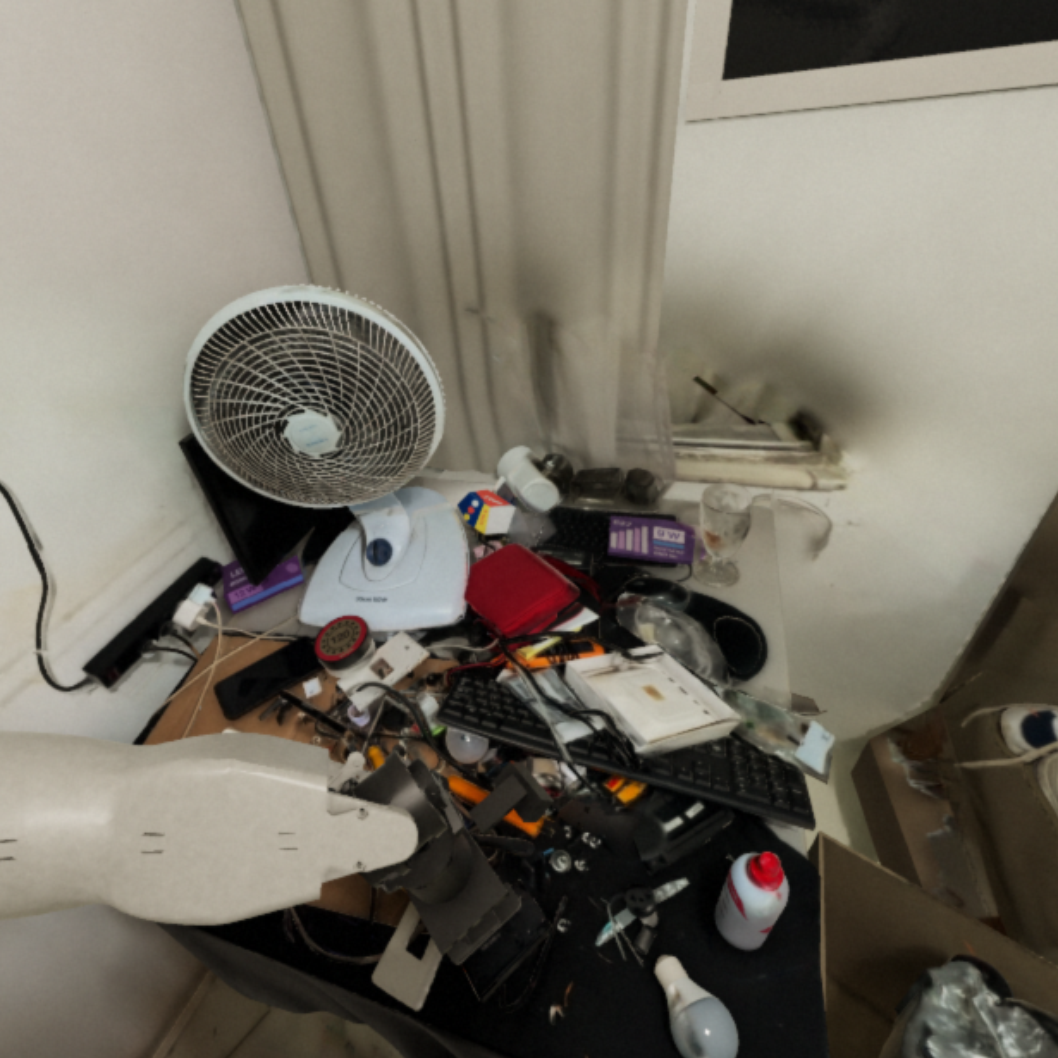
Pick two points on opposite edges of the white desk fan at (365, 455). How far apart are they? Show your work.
Physical size ≈ 29.2 cm
Edge pixels: (232, 476), (438, 444)
Size in the image = √((438 - 232)² + (476 - 444)²) = 208 px
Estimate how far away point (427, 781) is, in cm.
40.5
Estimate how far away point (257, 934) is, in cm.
66.1
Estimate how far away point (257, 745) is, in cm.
40.8
